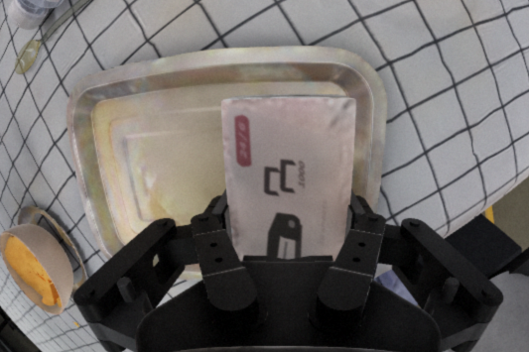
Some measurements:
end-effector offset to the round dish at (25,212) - left by 332 mm / down by 38 mm / forward by 45 mm
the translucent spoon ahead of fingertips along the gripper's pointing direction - 47 mm
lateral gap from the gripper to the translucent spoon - left by 274 mm
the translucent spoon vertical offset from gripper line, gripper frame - up by 134 mm
